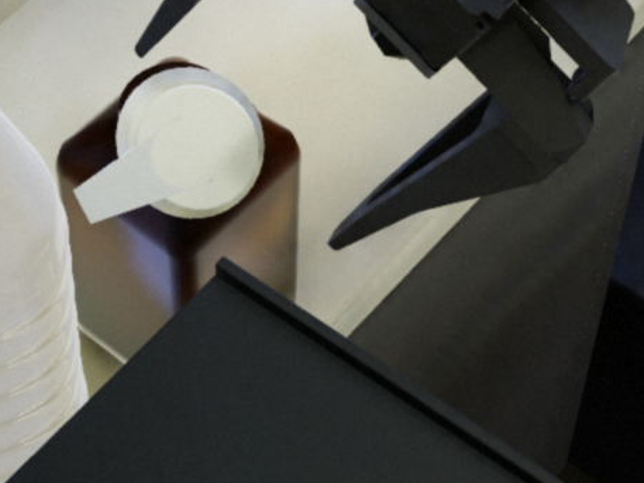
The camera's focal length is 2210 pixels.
[request] the spot at (126, 57) further than 50 centimeters from cam
(Y/N)
[reply] Y
[request] Give me the range from the camera to the spot at (558, 324). No need to be exact.
[reply] Around 108 centimeters.
[request] The spot at (505, 324) or the spot at (200, 276), farther from camera?
[reply] Farther: the spot at (505, 324)
[request] Depth-wise, the spot at (323, 237) or the spot at (143, 137): which comes first?
[reply] Going with the spot at (143, 137).
[request] How far does the spot at (199, 126) sit from the spot at (505, 324)? No need to be exact.
[reply] It comes to 45 centimeters.
[request] How far from the camera would you say the spot at (199, 126) is? No need to be exact.
[reply] The camera is 57 centimeters from the spot at (199, 126).
